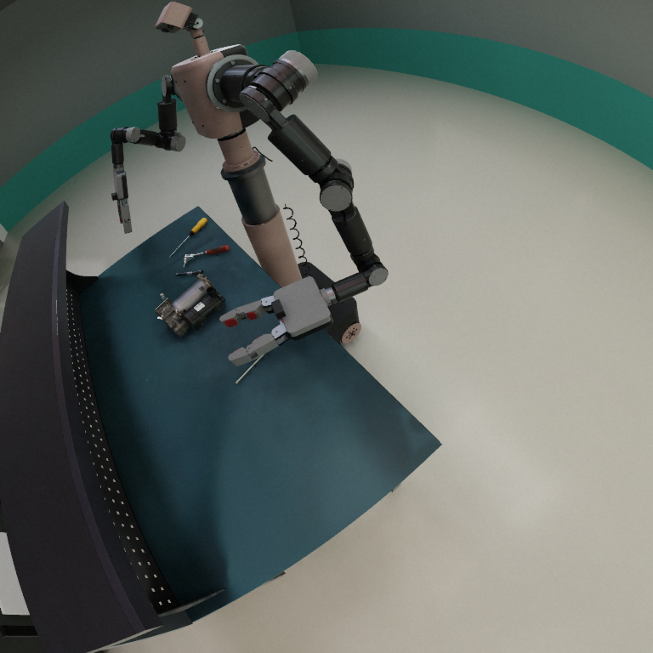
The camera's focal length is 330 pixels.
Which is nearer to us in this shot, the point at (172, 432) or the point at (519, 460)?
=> The point at (172, 432) is in front.
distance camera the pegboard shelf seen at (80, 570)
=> Approximately 26.9 cm.
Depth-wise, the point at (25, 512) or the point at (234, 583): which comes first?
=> That's the point at (25, 512).
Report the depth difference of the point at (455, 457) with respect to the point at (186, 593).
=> The point at (455, 457) sits 80.1 cm further back.
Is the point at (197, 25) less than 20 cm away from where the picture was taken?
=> No.
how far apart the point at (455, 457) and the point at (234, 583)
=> I get 113.4 cm.
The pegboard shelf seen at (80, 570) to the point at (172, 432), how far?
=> The distance is about 56.7 cm.
